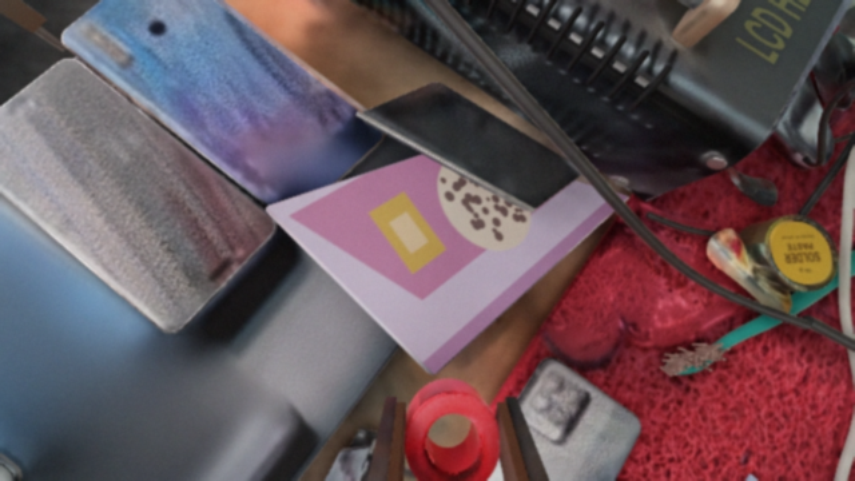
Determine the lateral and vertical displacement of the end effector required to align it with the grey phone seen at (126, 161) in the gripper's own frame. -> 0.179 meters to the left; 0.076 meters up
how far in front of the tool tip is the grey phone seen at (126, 161), along the approach -> 0.101 meters
What's the left-right separation from the fingertips to the teal toothbrush seen at (688, 360)? -> 0.152 meters to the right
How far away along the pointing direction is the teal toothbrush seen at (688, 360) from the gripper fingertips? -> 0.075 meters
